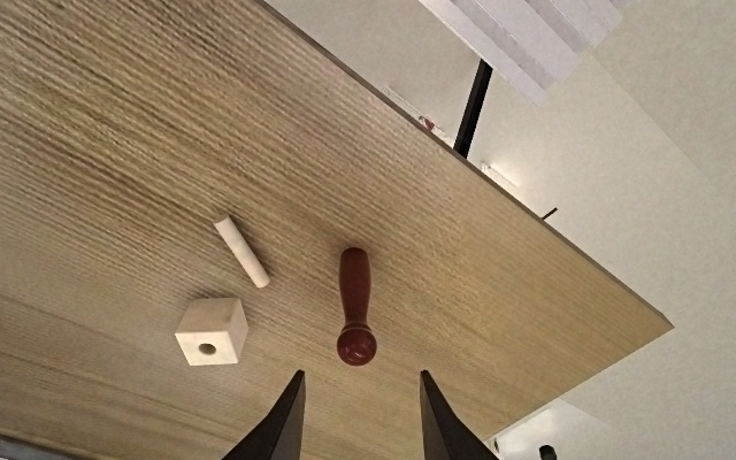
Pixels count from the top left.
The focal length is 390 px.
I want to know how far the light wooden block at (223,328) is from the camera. 22.1 cm, roughly.
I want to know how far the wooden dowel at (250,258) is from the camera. 21.7 cm, roughly.
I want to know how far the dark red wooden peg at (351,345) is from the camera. 16.7 cm, roughly.
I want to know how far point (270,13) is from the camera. 15.8 cm, roughly.
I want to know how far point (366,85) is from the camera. 17.8 cm, roughly.
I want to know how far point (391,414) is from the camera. 31.9 cm, roughly.
